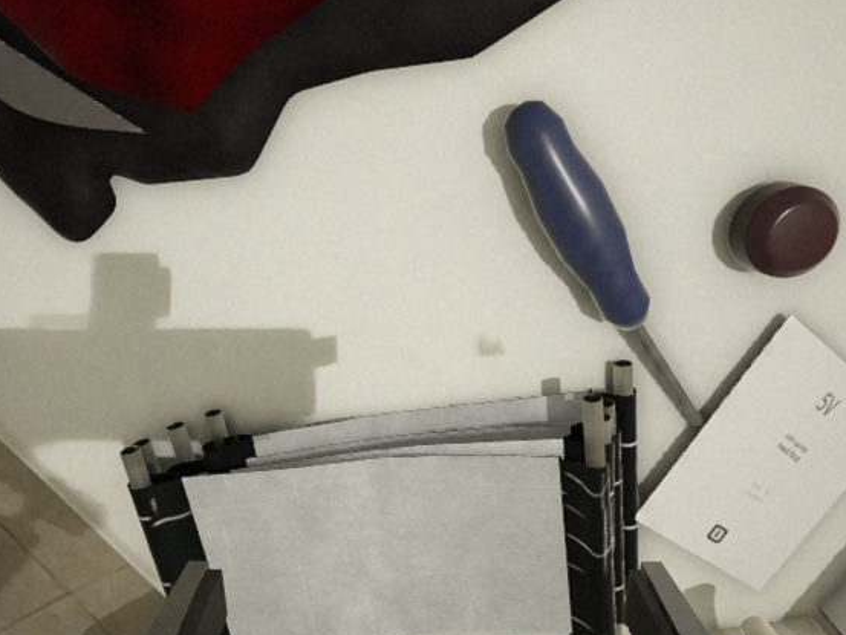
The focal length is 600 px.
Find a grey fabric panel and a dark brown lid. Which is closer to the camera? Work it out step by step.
Grey fabric panel: pixel (381, 554), depth ≈ 34.7 cm
Dark brown lid: pixel (767, 221), depth ≈ 28.0 cm
Comparison: 28.0 < 34.7
Closer: dark brown lid
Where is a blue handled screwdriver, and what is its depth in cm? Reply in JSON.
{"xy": [553, 193], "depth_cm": 27.0}
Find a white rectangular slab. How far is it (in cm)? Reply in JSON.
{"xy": [788, 464], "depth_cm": 34.1}
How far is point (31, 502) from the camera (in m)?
1.274
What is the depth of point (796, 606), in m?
0.388
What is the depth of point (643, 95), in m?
0.285
